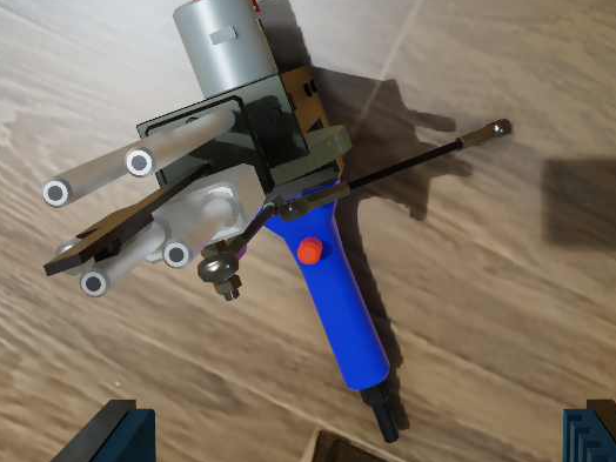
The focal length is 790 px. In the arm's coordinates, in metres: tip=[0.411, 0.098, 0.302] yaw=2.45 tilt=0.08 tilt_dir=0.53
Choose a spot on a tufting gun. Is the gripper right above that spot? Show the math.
Tufting gun: pixel (281, 155)
Going straight down, the gripper lands at: (384, 137)
Gap right in the picture ≈ -0.040 m
Gap up in the picture ≈ 0.011 m (as if seen from straight overhead; perspective puts the point's pixel below the landing spot)
Picture right, in the arm's axes = (cos(yaw), sin(yaw)) = (cos(2.45), sin(2.45)) = (-0.770, 0.638)
Picture up, in the arm's axes = (-sin(yaw), cos(yaw)) = (-0.638, -0.770)
Move = gap right × picture right + gap up × picture up = -0.040 × (-0.770, 0.638) + 0.011 × (-0.638, -0.770) = (0.024, -0.034) m
Goal = tip + move = (0.411, 0.098) + (0.024, -0.034) = (0.435, 0.064) m
Length of the move = √(0.024² + (-0.034)²) = 0.042 m
Lined up (within 0.02 m)? 0.042 ≥ 0.02, so no
